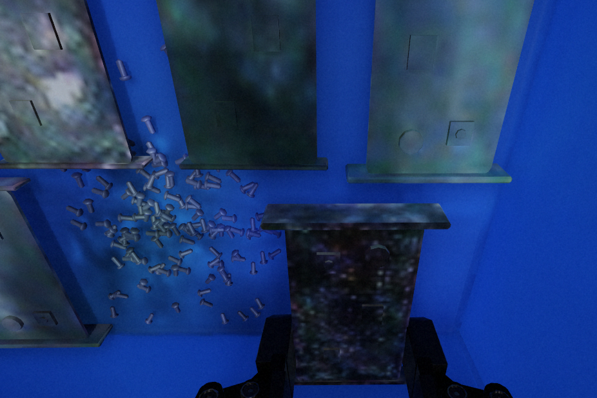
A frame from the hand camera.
What's the lateral misalignment of the rectangular metal plate at x=420, y=101 relative to the jaws?
Answer:
Right by 1.6 centimeters
How far does the hand need to go straight ahead to be even with the rectangular metal plate at x=420, y=101?
Answer:
1.4 centimeters
